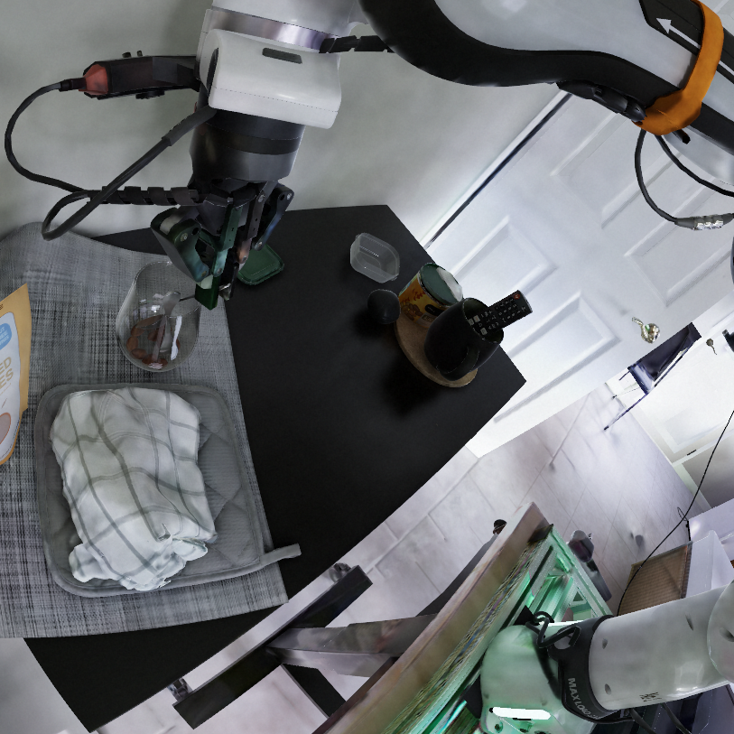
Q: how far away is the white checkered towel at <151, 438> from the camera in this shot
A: It's about 33.2 centimeters away.
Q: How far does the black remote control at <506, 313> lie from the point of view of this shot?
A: It's roughly 64.5 centimeters from the lens.
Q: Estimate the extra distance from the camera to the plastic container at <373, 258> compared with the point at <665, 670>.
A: 52.2 centimeters more distance.
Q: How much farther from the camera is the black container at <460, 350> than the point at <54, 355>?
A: 25.5 centimeters more distance.
